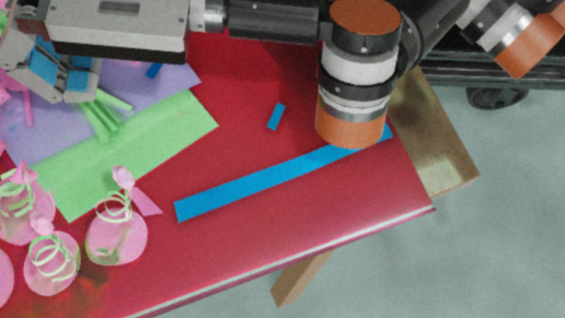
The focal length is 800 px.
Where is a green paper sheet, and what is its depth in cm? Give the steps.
Location: (70, 178)
Endpoints: (50, 193), (196, 99)
Apparent size = √((196 − 50)² + (193 − 99)²) = 174 px
True size ≈ 18.2 cm
Depth = focal length × true size / apparent size = 800 × 18.2 / 174 = 83.7 cm
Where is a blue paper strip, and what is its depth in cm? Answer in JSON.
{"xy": [199, 203], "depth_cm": 82.0}
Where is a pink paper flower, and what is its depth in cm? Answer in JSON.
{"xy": [109, 228], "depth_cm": 79.1}
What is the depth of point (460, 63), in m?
1.56
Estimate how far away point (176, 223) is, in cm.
81.3
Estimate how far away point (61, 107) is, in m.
0.82
